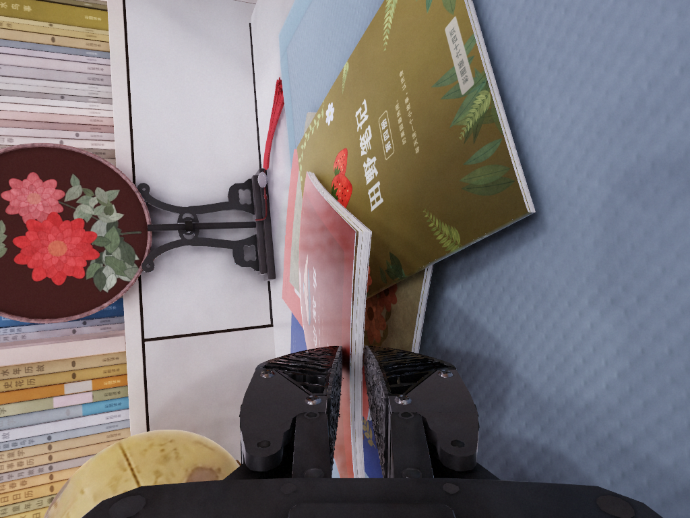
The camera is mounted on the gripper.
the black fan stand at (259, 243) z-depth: 602 millimeters
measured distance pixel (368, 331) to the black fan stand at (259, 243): 343 millimeters
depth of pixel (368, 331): 294 millimeters
